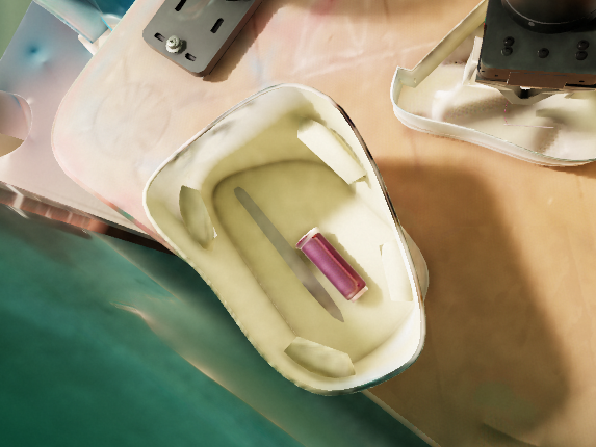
Operator: Where along the depth axis is the purple thread spool at pixel 318,255, counting from the camera? Round it.
Robot: 39 centimeters.
Operator: Find the distance between the beige sewing case at pixel 282,158 and the purple thread spool at pixel 318,255. Round it.
Robot: 9 centimeters.
Operator: what is distance of pixel 186,221 to the camera
Round it.
Robot: 35 centimeters.
Operator: How much distance separates the camera from the beige sewing case at pixel 282,158? Round it.
Robot: 43 centimeters.
Operator: whether pixel 512,34 is farther from the viewer than pixel 270,192
Write 1 for yes and 0 for no.
Robot: 0
Operator: What's the straight distance from pixel 512,34 over to pixel 552,19? Round it.
Robot: 2 centimeters.
